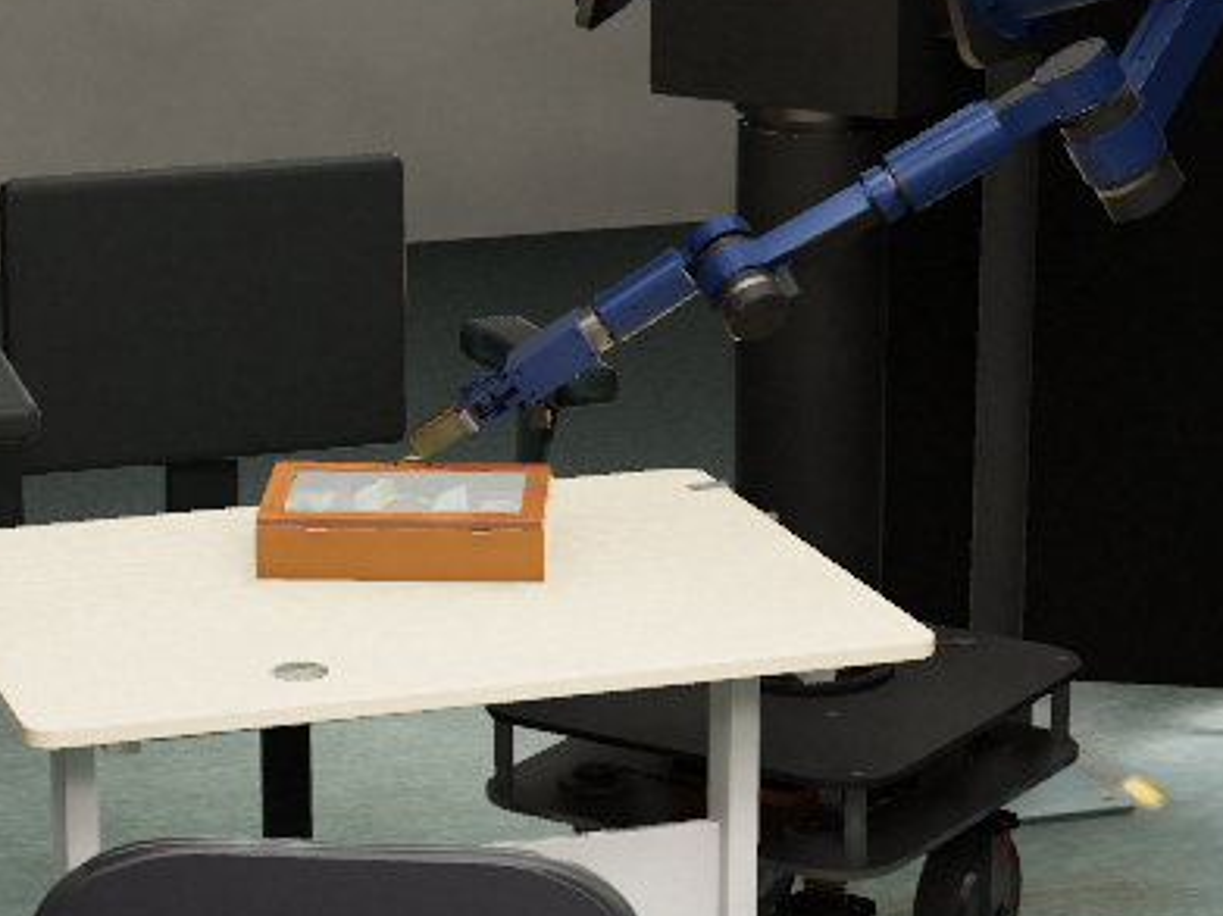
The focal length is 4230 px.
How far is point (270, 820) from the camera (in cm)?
432.1
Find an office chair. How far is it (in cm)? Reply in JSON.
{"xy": [123, 364], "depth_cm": 443.4}
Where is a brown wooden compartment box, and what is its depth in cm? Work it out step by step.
Pixel: (426, 517)
Edge pixels: (256, 517), (552, 521)
Size in pixels = √((552 − 256)² + (521 − 517)²) = 296 px
True size ≈ 26.7 cm
Distance from the camera = focal length × true size / size in pixels = 4230 × 26.7 / 296 = 381.6 cm
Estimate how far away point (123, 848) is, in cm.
290.1
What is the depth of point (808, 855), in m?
4.27
